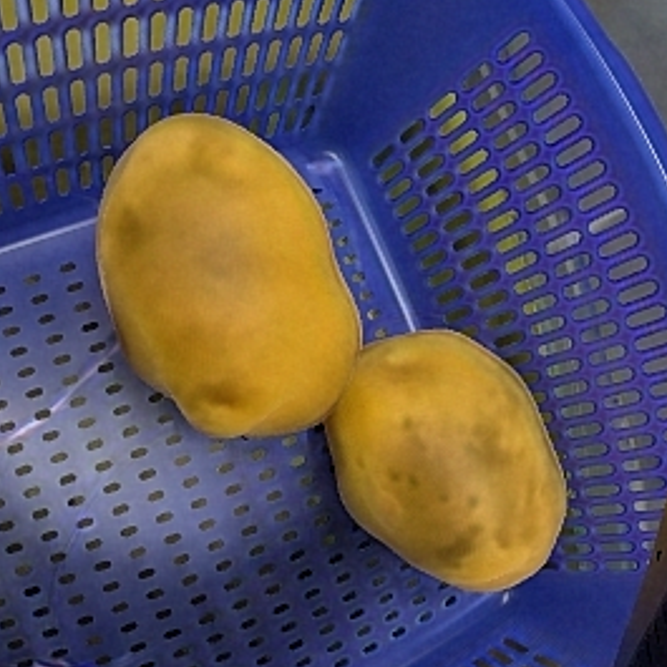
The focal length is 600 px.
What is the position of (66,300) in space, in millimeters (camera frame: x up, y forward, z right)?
(10, 177, -84)

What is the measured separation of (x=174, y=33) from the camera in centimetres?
13.7

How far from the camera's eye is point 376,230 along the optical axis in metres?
0.224

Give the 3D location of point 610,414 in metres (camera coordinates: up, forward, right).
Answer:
(-0.024, 0.171, 0.085)

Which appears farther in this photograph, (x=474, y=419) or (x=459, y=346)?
(x=459, y=346)

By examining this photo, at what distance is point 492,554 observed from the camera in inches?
5.92

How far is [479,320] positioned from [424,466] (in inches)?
2.73

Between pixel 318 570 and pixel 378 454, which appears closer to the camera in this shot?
pixel 378 454

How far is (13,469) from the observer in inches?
6.29

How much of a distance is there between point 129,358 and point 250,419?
0.119ft

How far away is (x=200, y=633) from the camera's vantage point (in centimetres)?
17.2

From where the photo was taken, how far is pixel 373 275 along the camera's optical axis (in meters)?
0.221

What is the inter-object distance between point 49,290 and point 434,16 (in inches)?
5.93

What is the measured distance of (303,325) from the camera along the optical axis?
14.1cm

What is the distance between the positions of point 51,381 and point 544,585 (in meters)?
0.189

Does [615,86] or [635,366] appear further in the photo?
[635,366]

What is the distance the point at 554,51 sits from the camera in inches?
5.83

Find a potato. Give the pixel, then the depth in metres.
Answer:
(190,268), 0.127 metres
